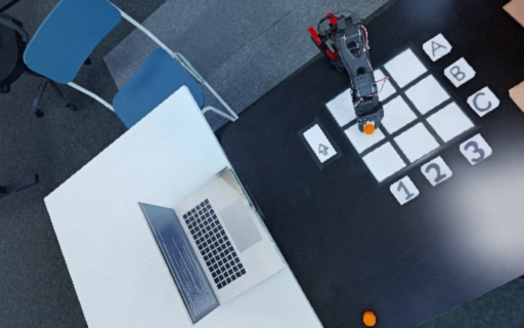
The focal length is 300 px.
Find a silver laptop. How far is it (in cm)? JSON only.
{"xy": [238, 250], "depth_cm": 95.8}
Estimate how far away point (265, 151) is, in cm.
99.7
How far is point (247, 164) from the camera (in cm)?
101.3
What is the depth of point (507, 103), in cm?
79.6
